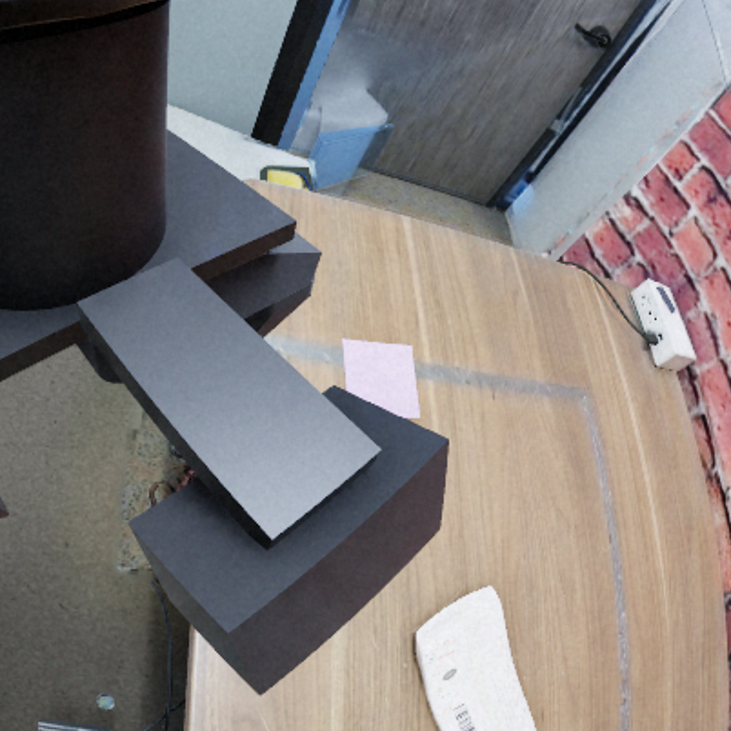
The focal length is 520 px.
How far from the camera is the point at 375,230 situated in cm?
60.1

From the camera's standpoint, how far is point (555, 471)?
0.555 m

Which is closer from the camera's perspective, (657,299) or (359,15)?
(657,299)

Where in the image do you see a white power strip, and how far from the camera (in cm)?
[677,353], 70.8 cm

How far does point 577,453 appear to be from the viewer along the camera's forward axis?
58.3 centimetres

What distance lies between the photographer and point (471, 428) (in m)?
0.529

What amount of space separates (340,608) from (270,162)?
5.473ft

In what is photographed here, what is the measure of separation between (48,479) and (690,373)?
4.398ft

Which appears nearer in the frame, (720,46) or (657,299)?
(657,299)

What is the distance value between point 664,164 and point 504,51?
3.697 ft

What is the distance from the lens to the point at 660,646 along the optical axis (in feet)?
1.702

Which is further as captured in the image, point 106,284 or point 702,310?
point 702,310

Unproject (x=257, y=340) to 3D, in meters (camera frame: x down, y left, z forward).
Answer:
(-0.004, 0.016, 0.077)

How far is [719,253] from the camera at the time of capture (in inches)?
27.82

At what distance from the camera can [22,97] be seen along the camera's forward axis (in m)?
0.054

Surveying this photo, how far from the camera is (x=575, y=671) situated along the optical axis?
1.496 feet

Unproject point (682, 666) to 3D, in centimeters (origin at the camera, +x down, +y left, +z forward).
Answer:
(39.4, -43.3, 52.1)

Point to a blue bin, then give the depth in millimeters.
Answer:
(351, 144), 1732 millimeters

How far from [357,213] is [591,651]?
0.570 meters
